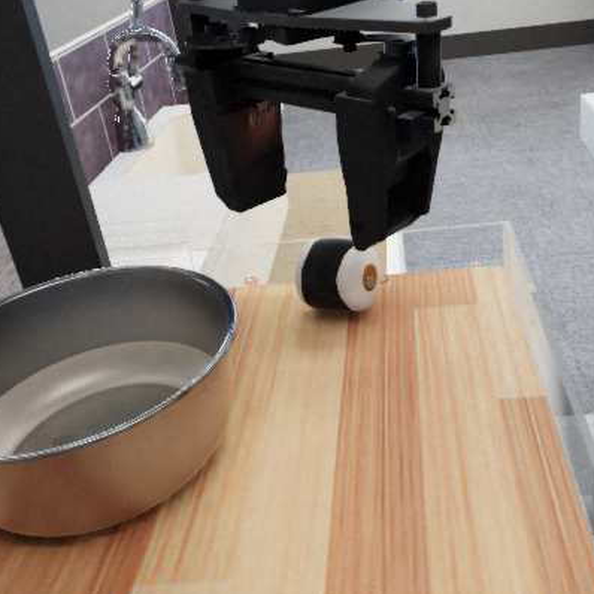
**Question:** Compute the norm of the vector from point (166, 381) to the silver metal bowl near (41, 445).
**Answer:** Measured point to point, point (166, 381) and the silver metal bowl near (41, 445) are 5.5 cm apart.

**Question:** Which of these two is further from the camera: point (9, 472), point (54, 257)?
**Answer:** Of the two, point (9, 472) and point (54, 257), the farther is point (54, 257).

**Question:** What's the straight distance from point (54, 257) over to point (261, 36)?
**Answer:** Point (54, 257) and point (261, 36) sit about 21.5 cm from each other.

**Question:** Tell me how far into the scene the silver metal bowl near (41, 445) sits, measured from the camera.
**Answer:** The silver metal bowl near (41, 445) appears at a camera distance of 30.7 cm.

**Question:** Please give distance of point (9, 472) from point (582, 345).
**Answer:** Going straight from point (9, 472) to point (582, 345) covers 113.9 cm.

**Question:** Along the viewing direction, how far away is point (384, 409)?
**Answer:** Point (384, 409) sits 29.2 cm from the camera.

